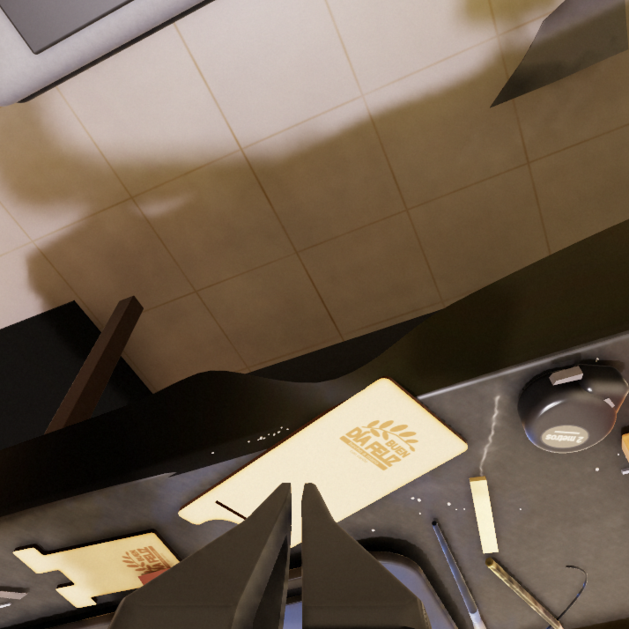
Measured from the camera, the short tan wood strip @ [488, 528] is 39 centimeters away.
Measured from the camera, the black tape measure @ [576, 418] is 29 centimeters away.
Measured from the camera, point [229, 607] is 9 centimeters away.
